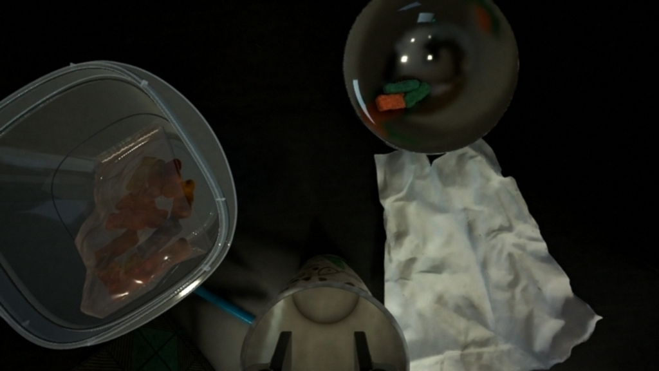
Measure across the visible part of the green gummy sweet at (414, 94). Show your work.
Real size ≈ 2.6 cm
Endpoints: (404, 102), (429, 85)
Size in the image = √((429 - 404)² + (102 - 85)²) = 30 px
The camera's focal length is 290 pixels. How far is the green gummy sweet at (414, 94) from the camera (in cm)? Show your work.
Distance from the camera = focal length × real size / size in the image = 290 × 2.6 / 30 = 25.1 cm
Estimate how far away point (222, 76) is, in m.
0.26
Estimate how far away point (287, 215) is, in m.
0.26
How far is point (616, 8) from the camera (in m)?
0.26
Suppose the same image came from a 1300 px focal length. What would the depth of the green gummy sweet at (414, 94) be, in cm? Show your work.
Distance from the camera = focal length × real size / size in the image = 1300 × 2.6 / 30 = 112.7 cm
